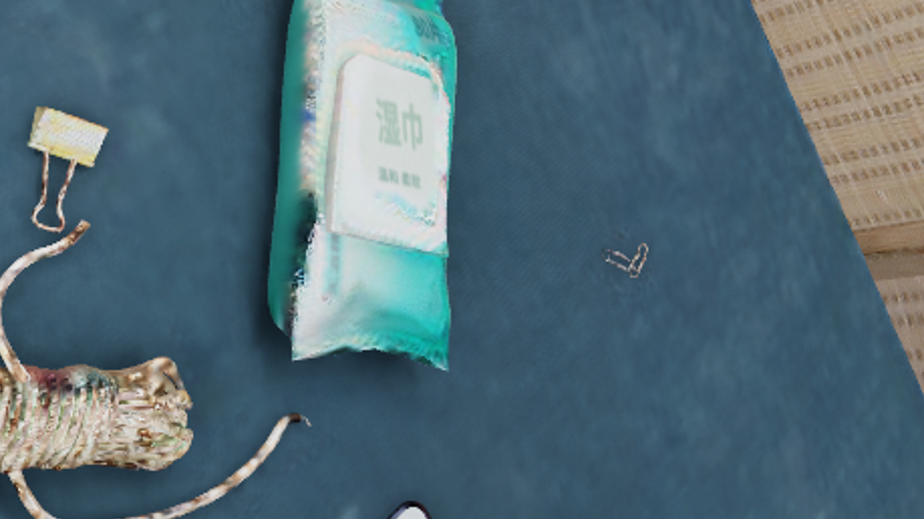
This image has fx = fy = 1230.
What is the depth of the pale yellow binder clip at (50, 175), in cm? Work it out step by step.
Physical size ≈ 5.1 cm
Edge pixels: (34, 222), (72, 117)
Apparent size = √((72 - 34)² + (222 - 117)²) = 112 px
Depth = focal length × physical size / apparent size = 1230 × 5.1 / 112 = 56.0 cm
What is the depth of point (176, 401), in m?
0.54
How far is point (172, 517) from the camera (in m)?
0.56
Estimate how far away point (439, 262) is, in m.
0.62
